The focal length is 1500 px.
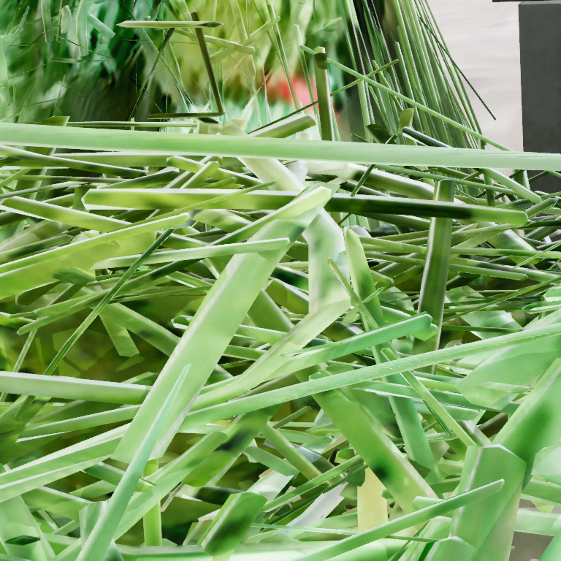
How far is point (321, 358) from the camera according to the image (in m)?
0.227

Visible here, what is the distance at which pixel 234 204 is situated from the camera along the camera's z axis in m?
0.273

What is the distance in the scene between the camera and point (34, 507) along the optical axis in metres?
0.217

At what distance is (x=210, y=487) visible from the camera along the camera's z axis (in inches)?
11.54

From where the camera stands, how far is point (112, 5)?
907mm

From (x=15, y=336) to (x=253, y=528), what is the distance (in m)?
0.129

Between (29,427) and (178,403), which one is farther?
(29,427)

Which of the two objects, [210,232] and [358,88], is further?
[358,88]

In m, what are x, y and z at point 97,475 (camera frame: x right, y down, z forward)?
(-0.026, 0.028, 0.216)

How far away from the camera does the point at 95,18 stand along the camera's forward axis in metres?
0.895

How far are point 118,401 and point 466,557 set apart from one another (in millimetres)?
75

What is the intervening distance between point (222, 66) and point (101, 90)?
0.243 ft

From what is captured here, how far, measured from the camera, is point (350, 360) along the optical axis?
30.6cm

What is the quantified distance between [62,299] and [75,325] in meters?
0.099

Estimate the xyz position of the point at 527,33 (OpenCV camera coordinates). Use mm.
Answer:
(124, -124, 753)

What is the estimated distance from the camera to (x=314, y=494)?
0.339 m

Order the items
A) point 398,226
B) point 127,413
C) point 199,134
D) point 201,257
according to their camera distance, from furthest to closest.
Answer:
point 398,226
point 201,257
point 127,413
point 199,134
